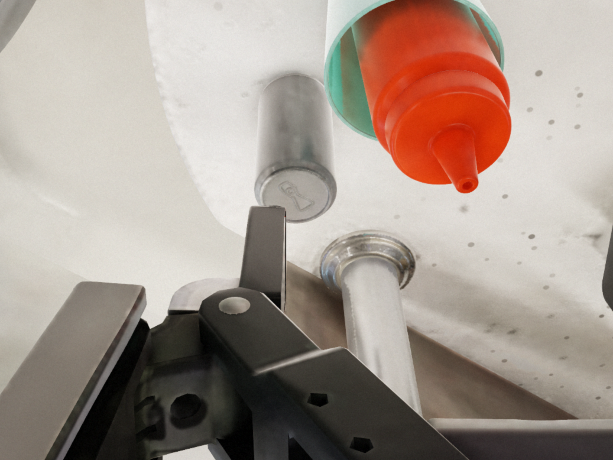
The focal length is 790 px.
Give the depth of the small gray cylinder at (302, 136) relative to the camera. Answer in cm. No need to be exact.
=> 26 centimetres
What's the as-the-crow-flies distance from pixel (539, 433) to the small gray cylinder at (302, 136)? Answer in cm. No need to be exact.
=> 18 centimetres
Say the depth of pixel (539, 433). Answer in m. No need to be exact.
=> 0.10 metres
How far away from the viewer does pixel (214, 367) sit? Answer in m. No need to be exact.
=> 0.12 metres
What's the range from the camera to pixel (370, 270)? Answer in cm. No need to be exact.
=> 34 centimetres
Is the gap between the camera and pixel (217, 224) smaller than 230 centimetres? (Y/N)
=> Y
